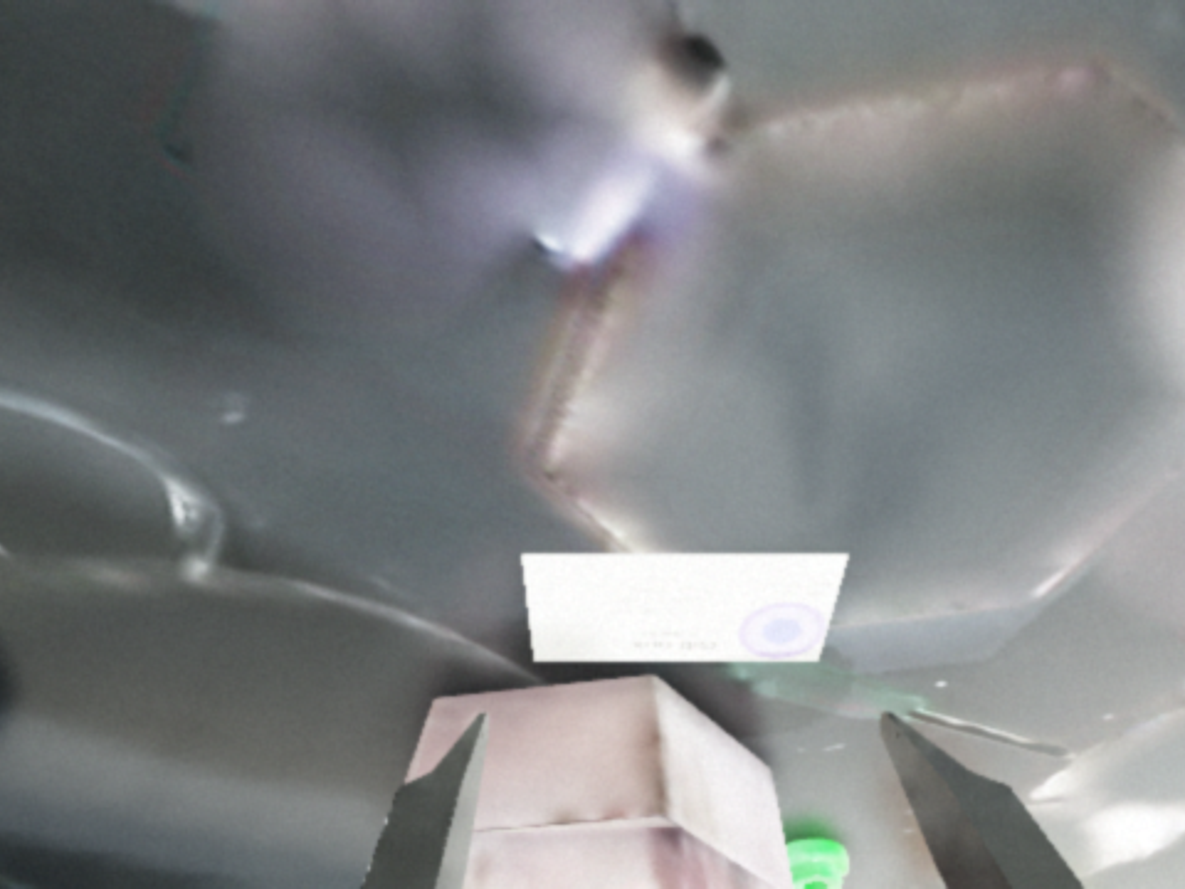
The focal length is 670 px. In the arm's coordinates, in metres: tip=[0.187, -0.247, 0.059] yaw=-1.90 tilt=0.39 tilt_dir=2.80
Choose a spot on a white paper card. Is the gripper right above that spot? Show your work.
White paper card: pixel (719, 608)
Going straight down, the gripper lands at: (674, 612)
Error right in the picture ≈ 0.013 m
Error up in the picture ≈ 0.002 m
Picture right, in the arm's axes = (cos(yaw), sin(yaw)) = (cos(-1.90), sin(-1.90)) = (-0.323, -0.946)
Picture up, in the arm's axes = (-sin(yaw), cos(yaw)) = (0.946, -0.323)
Move = error right × picture right + error up × picture up = 0.013 × (-0.323, -0.946) + 0.002 × (0.946, -0.323) = (-0.002, -0.013) m
Target = tip + move = (0.187, -0.247) + (-0.002, -0.013) = (0.185, -0.260) m
Length of the move = √((-0.002)² + (-0.013)²) = 0.013 m
Lined up (within 0.02 m)? 0.013 < 0.02, so yes
